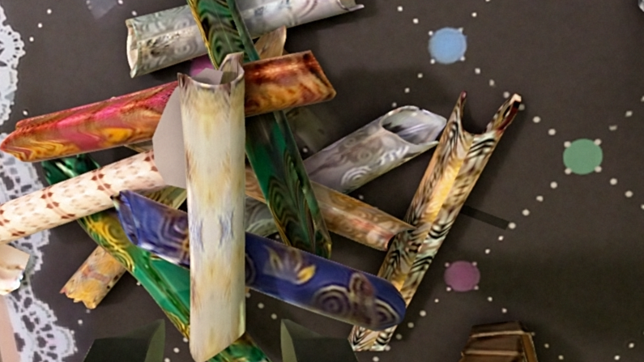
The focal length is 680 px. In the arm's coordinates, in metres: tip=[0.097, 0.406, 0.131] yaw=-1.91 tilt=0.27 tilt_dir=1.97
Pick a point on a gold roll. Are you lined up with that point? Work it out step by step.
Gold roll: pixel (438, 206)
Going straight down, the gripper lands at: (243, 278)
Error right in the image ~ 0.064 m
Error up in the image ~ 0.005 m
Image right, in the arm's axes = (cos(yaw), sin(yaw)) = (cos(-1.91), sin(-1.91)) = (-0.333, -0.943)
Image up, in the arm's axes = (-sin(yaw), cos(yaw)) = (0.943, -0.333)
Move = error right * image right + error up * image up = 0.064 * (-0.333, -0.943) + 0.005 * (0.943, -0.333) = (-0.017, -0.062) m
Goal = tip + move = (0.097, 0.406) + (-0.017, -0.062) = (0.080, 0.344) m
Length of the move = sqrt((-0.017)**2 + (-0.062)**2) = 0.064 m
Lined up (within 0.02 m)? 0.064 >= 0.02, so no
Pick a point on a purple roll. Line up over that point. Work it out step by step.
Purple roll: pixel (322, 283)
Going straight down, the gripper lands at: (243, 278)
Error right in the image ~ 0.024 m
Error up in the image ~ -0.005 m
Image right, in the arm's axes = (cos(yaw), sin(yaw)) = (cos(-1.91), sin(-1.91)) = (-0.333, -0.943)
Image up, in the arm's axes = (-sin(yaw), cos(yaw)) = (0.943, -0.333)
Move = error right * image right + error up * image up = 0.024 * (-0.333, -0.943) + (-0.005) * (0.943, -0.333) = (-0.013, -0.021) m
Goal = tip + move = (0.097, 0.406) + (-0.013, -0.021) = (0.084, 0.385) m
Length of the move = sqrt((-0.013)**2 + (-0.021)**2) = 0.025 m
Already lined up (within 0.02 m)? 0.025 >= 0.02, so no
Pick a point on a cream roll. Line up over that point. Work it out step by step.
Cream roll: pixel (206, 153)
Going straight down, the gripper lands at: (243, 278)
Error right in the image ~ -0.012 m
Error up in the image ~ 0.039 m
Image right, in the arm's axes = (cos(yaw), sin(yaw)) = (cos(-1.91), sin(-1.91)) = (-0.333, -0.943)
Image up, in the arm's axes = (-sin(yaw), cos(yaw)) = (0.943, -0.333)
Move = error right * image right + error up * image up = -0.012 * (-0.333, -0.943) + 0.039 * (0.943, -0.333) = (0.041, -0.002) m
Goal = tip + move = (0.097, 0.406) + (0.041, -0.002) = (0.138, 0.404) m
Length of the move = sqrt(0.041**2 + (-0.002)**2) = 0.041 m
Already lined up (within 0.02 m)? 0.041 >= 0.02, so no
